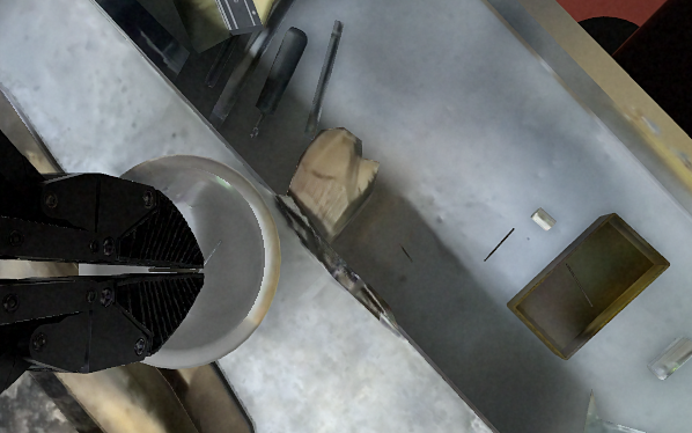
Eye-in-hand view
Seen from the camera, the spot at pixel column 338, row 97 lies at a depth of 470 mm.
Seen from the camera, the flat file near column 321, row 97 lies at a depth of 468 mm.
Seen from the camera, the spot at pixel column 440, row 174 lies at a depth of 448 mm.
